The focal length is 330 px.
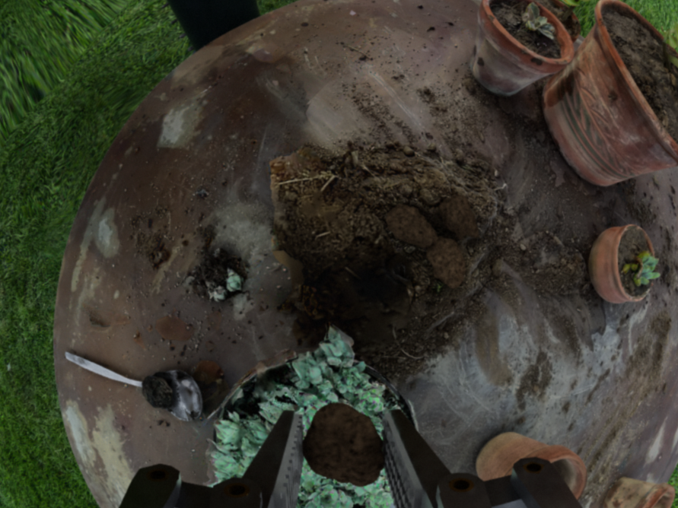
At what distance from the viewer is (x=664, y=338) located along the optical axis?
32.4 cm

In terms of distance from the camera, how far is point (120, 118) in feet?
3.429

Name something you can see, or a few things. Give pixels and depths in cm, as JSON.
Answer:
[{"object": "weathered terracotta pot", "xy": [504, 44], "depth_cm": 24.0}, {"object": "large terracotta pot", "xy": [623, 61], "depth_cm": 17.8}]

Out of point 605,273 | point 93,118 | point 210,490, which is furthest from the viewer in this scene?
point 93,118

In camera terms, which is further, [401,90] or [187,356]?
[401,90]

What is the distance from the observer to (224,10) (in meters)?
0.415

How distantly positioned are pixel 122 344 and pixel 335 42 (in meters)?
0.438

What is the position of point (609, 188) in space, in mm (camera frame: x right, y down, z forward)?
(373, -88, 334)

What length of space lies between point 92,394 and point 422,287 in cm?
41.1

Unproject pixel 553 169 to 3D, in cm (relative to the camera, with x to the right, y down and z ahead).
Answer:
(26.2, -10.2, 32.9)

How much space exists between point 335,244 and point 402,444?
22.0 centimetres

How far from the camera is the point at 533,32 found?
0.228m

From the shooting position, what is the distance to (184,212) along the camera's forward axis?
31.2cm

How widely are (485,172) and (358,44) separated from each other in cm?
21.6

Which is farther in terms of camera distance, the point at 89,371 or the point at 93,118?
the point at 93,118

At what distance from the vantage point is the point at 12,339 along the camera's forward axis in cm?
92.5

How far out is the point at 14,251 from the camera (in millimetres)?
983

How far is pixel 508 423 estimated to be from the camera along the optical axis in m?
0.306
